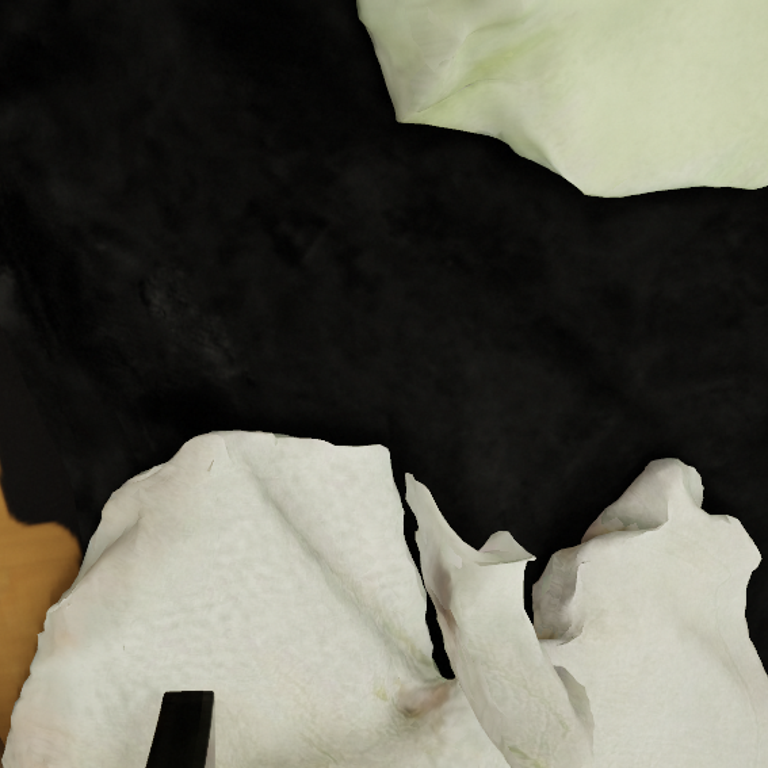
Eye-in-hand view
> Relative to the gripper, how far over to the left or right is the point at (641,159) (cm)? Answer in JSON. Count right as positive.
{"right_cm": 6.0}
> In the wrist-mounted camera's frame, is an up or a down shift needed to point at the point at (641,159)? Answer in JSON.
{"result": "up"}
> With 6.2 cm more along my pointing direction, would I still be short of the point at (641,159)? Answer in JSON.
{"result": true}
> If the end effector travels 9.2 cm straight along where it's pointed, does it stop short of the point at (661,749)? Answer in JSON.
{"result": true}
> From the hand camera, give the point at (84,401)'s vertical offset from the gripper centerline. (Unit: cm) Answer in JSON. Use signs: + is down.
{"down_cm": -1.6}
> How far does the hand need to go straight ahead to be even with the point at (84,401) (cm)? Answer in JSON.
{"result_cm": 17.9}
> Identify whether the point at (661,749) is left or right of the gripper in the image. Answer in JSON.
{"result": "right"}
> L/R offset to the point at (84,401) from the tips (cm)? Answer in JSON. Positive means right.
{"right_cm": -9.6}
